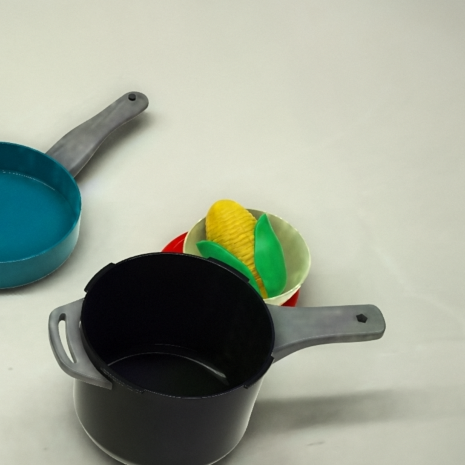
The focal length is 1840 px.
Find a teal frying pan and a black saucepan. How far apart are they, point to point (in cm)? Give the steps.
Teal frying pan: at (19, 197), depth ≈ 125.1 cm
Black saucepan: at (153, 335), depth ≈ 116.0 cm
Gap in the image plane ≈ 12.7 cm
Depth gap = 125.1 - 116.0 = 9.1 cm
Total distance = √(gap in the image plane² + depth gap²) = √(12.7² + 9.1²) = 15.6 cm
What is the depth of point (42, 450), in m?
1.106
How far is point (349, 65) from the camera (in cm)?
137.2
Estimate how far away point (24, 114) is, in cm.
131.2
